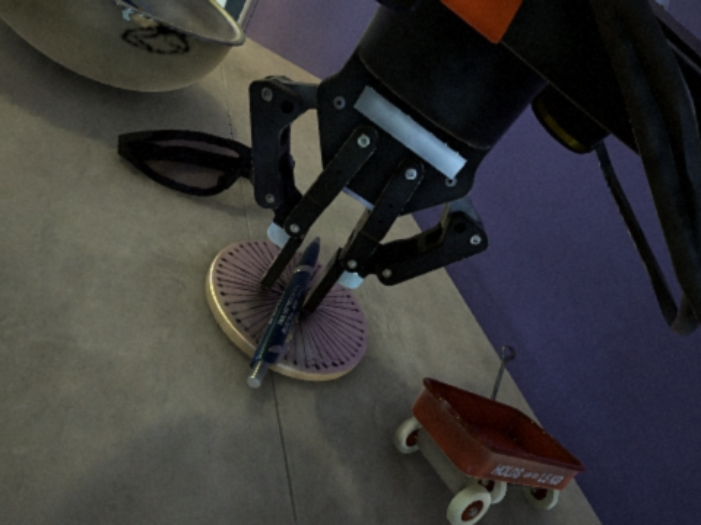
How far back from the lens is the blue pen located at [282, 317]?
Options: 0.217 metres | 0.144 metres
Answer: 0.217 metres
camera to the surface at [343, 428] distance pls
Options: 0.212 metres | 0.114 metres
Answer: 0.212 metres
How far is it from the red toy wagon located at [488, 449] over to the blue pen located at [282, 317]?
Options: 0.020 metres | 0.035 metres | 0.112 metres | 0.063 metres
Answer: 0.112 metres
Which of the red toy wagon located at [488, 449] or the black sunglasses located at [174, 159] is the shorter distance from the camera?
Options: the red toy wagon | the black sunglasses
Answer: the red toy wagon
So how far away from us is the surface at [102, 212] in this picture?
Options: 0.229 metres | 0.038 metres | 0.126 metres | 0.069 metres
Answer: 0.229 metres
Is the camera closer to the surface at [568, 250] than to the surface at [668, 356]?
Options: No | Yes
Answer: No
